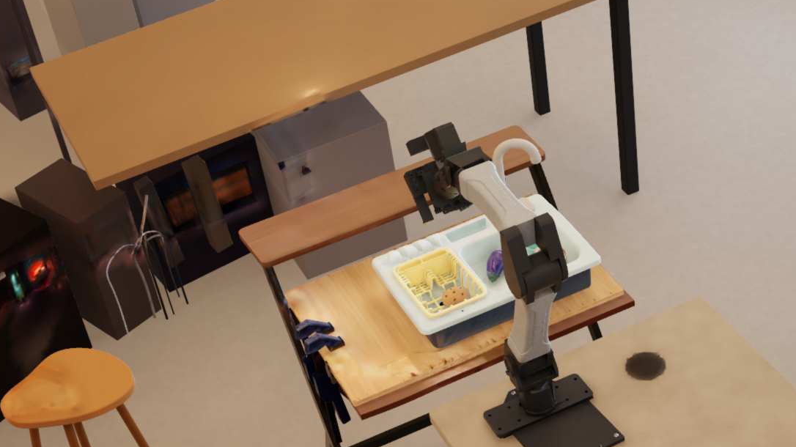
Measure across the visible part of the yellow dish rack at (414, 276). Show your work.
Actual size ≈ 13.2 cm
Edge pixels: (409, 294), (469, 269)
Size in the image = √((469 - 409)² + (294 - 269)²) = 65 px
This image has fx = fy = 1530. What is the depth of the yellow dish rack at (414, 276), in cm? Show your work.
Depth = focal length · actual size / size in the image = 1530 · 13.2 / 65 = 310.7 cm
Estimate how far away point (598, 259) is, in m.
2.99
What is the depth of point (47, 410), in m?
3.49
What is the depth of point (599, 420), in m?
2.79
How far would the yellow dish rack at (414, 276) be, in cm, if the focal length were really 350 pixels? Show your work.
Depth = focal length · actual size / size in the image = 350 · 13.2 / 65 = 71.1 cm
